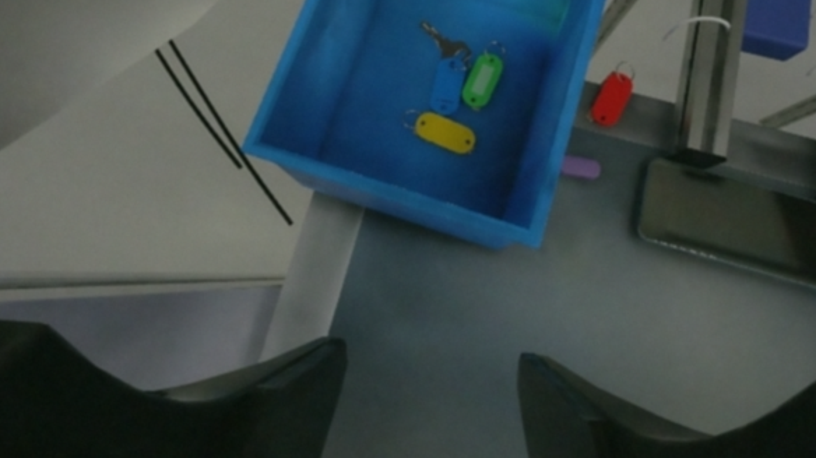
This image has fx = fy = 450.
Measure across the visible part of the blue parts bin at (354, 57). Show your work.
Real size ≈ 16.6 cm
Edges: (300, 10), (581, 92)
Size in the image = √((581 - 300)² + (92 - 10)²) = 293 px
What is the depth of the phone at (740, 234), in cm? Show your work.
Real size ≈ 6.8 cm
Edges: (732, 267), (755, 184)
Size in the image = √((755 - 732)² + (267 - 184)²) = 86 px
Distance = focal length · real size / size in the image = 450 · 6.8 / 86 = 35.6 cm
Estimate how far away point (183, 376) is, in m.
0.251
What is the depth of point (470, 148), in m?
0.349
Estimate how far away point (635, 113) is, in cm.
36.8
